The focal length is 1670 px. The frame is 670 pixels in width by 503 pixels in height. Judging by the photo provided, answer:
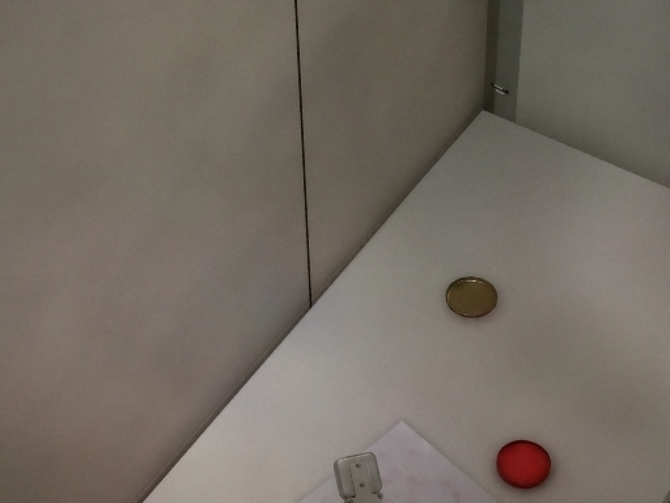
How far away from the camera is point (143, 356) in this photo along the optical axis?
1.809 meters

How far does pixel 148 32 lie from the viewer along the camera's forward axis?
155.6cm

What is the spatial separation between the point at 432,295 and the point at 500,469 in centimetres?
28.2

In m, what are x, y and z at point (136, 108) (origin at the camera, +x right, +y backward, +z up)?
(-0.189, -1.592, 0.136)

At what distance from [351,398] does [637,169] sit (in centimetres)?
54.2

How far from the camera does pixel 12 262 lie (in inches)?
59.78

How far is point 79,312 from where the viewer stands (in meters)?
1.655

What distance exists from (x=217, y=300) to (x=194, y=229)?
0.469 feet

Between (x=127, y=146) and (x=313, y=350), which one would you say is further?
(x=313, y=350)

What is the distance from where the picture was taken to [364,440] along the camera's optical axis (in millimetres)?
1985

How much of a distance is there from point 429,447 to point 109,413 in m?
0.400

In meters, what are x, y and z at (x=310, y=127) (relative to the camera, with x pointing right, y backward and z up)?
(-0.028, -1.933, 0.143)

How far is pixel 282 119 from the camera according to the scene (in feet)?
6.109

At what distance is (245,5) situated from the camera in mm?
1690

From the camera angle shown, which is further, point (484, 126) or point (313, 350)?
point (484, 126)

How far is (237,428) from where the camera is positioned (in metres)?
2.000

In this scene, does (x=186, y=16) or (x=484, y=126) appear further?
(x=484, y=126)

